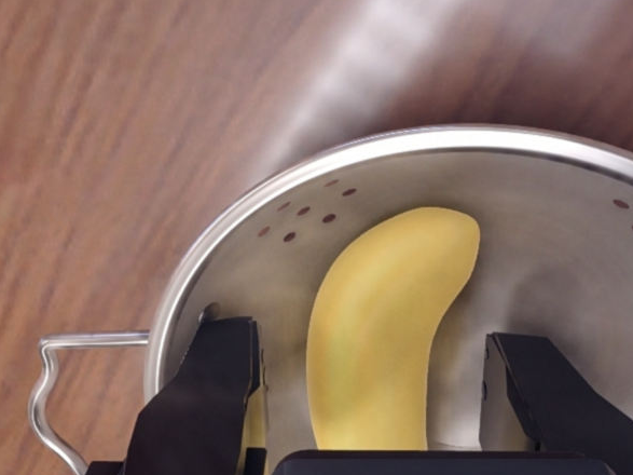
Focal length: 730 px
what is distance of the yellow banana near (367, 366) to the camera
120 millimetres.
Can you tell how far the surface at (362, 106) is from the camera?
132 millimetres.
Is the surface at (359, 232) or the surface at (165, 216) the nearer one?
The surface at (359, 232).
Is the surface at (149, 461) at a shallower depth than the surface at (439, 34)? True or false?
True.
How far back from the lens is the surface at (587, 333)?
132 millimetres.
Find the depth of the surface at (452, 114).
129 millimetres.
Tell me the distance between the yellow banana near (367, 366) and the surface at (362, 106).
46 millimetres.
